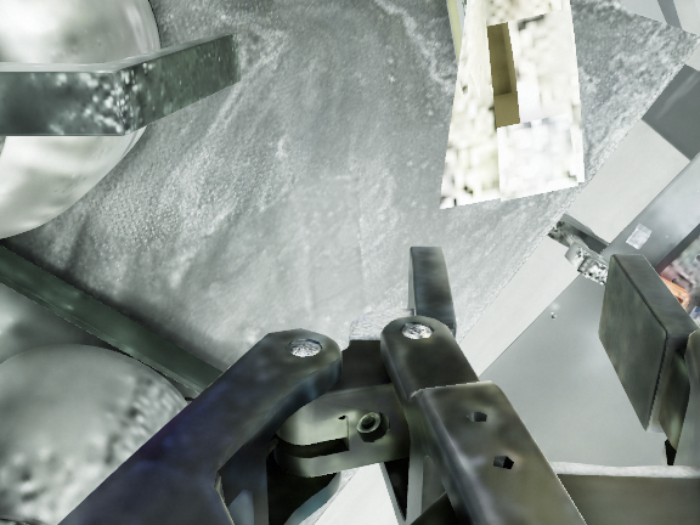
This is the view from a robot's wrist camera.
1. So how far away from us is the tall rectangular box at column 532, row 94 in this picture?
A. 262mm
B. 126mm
A
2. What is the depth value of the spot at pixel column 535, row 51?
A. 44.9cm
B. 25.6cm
B
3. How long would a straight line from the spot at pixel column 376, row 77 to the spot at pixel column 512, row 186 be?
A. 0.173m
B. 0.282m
A
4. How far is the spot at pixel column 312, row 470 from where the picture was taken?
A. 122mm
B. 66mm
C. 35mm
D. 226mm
A
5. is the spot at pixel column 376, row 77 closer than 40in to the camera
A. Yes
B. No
A
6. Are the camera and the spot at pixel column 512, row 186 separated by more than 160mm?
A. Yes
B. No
A
